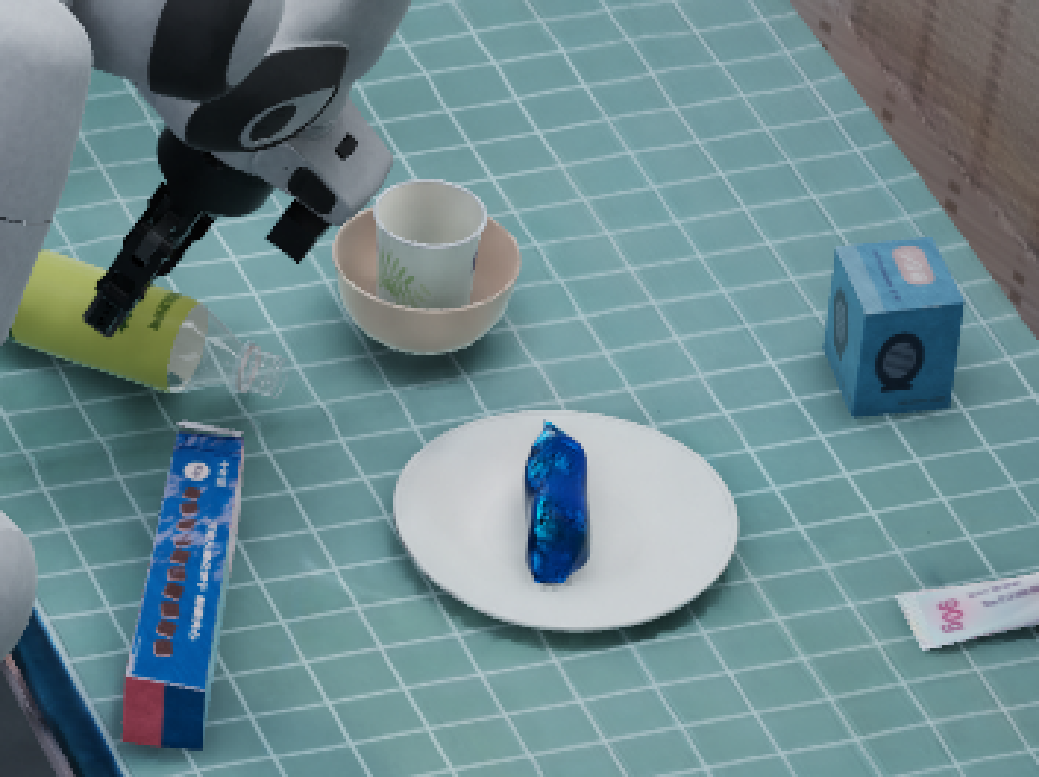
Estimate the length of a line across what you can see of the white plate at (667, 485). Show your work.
Actual span ≈ 20.3 cm
Opposite edges: (396, 521), (736, 521)
Span in the image = 736 − 396 = 340 px
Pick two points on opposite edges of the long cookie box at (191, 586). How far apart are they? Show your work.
Actual span ≈ 4.6 cm
Opposite edges: (147, 580), (225, 592)
Span in the image = √((225 − 147)² + (592 − 580)²) = 79 px
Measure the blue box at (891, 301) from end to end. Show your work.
Actual span ≈ 10.6 cm
Opposite edges: (885, 240), (902, 412)
Span in the image = √((902 − 885)² + (412 − 240)²) = 173 px
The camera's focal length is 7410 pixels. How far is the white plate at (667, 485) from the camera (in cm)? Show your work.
Distance from the camera = focal length × actual span ÷ span in the image = 7410 × 20.3 ÷ 340 = 442.4 cm
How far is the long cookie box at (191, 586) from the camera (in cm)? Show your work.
Distance from the camera = focal length × actual span ÷ span in the image = 7410 × 4.6 ÷ 79 = 431.5 cm
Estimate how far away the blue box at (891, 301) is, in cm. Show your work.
Distance from the camera = focal length × actual span ÷ span in the image = 7410 × 10.6 ÷ 173 = 454.0 cm
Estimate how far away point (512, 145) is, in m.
4.745
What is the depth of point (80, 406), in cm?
450.8
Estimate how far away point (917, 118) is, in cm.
525.2
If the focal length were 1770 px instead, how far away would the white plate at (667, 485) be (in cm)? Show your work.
Distance from the camera = focal length × actual span ÷ span in the image = 1770 × 20.3 ÷ 340 = 105.7 cm
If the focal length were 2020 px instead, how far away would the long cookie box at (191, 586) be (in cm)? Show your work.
Distance from the camera = focal length × actual span ÷ span in the image = 2020 × 4.6 ÷ 79 = 117.6 cm
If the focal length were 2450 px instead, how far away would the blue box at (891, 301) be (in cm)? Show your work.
Distance from the camera = focal length × actual span ÷ span in the image = 2450 × 10.6 ÷ 173 = 150.1 cm
